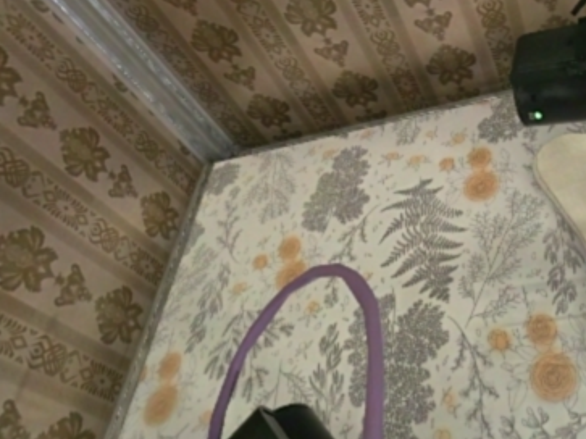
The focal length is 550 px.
### Please tell me the depth of point column 391, row 373 as seen from the camera. Round it. Answer in a sentence.
I'd estimate 54 centimetres.

### What depth would a depth sensor at the camera report for point column 370, row 321? Round it. Tell me briefly.
Around 22 centimetres.

### If I'm looking through this camera, how far away is point column 234, row 436? Round it. Tell me briefly.
Depth: 27 centimetres.

### Looking at this photo, is point column 179, row 100 or point column 4, row 310 farther from where the picture was taken? Answer in a sentence.
The more distant is point column 179, row 100.

### Estimate depth: point column 573, row 433. Round it. Answer in a sentence.
It's roughly 43 centimetres from the lens.

### Camera-to-point column 157, row 152 range? Round it. Answer in a sentence.
It's roughly 82 centimetres from the lens.

